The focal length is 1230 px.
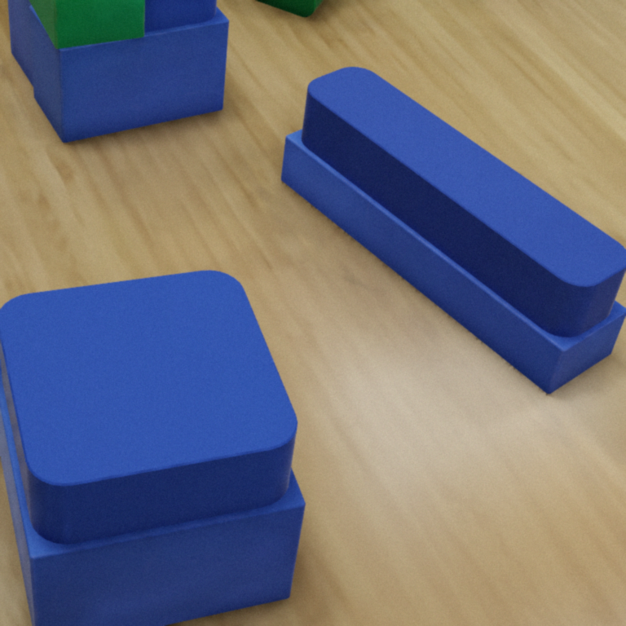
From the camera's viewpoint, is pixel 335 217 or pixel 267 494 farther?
pixel 335 217

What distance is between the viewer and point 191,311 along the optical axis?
0.296 m

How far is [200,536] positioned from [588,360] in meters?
0.151

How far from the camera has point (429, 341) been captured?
1.257ft

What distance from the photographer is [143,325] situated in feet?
0.954

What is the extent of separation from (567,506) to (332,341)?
0.087 m

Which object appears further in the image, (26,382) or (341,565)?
(341,565)

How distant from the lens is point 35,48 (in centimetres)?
43.5

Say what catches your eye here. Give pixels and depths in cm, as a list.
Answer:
- long blue toy brick [417, 186]: 38.1 cm
- short blue toy brick [187, 426]: 26.9 cm

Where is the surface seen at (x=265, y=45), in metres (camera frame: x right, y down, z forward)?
(-0.019, -0.108, 0.499)

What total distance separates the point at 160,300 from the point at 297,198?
139 mm

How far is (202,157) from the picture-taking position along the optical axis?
439 millimetres

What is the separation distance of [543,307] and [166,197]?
0.450ft

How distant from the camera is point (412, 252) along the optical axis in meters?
0.394

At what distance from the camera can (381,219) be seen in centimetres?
39.9

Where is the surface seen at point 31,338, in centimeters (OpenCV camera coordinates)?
(-6.5, 0.6, 28.4)

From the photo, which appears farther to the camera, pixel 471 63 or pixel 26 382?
pixel 471 63

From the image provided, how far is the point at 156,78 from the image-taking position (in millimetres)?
437
